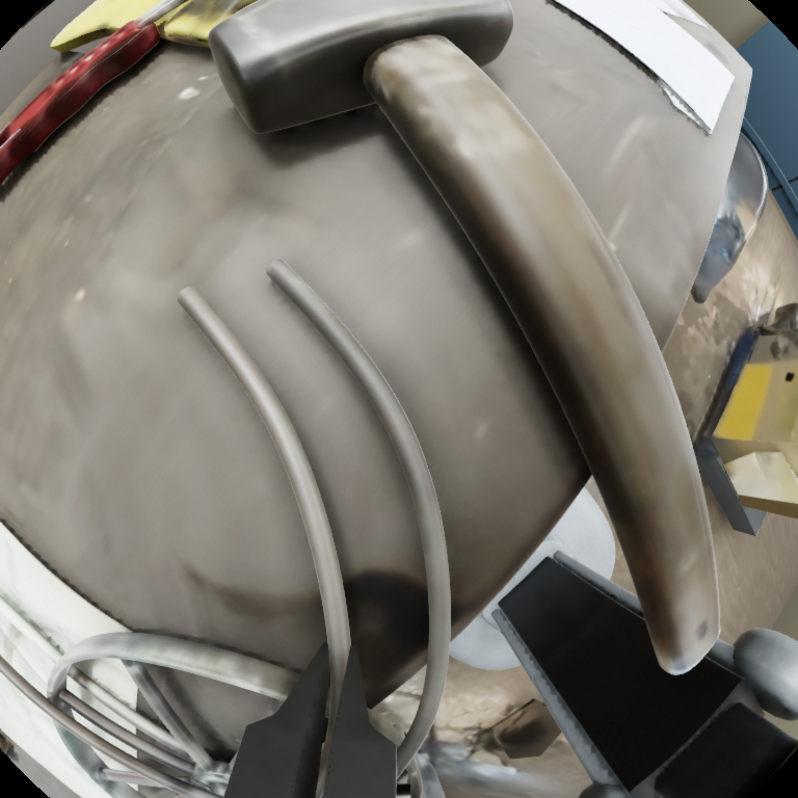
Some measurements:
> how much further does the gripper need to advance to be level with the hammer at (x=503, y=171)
0.020 m
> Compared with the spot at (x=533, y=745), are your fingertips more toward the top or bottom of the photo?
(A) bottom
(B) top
B
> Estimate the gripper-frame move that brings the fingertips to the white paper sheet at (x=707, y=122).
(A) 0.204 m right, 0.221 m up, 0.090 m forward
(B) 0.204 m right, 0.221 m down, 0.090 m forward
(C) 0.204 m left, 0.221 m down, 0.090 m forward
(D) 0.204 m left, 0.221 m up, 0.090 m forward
A
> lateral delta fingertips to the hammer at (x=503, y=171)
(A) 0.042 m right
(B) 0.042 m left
A
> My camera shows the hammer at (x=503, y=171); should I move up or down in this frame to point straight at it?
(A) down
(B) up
B
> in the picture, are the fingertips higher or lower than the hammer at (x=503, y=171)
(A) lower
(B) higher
A
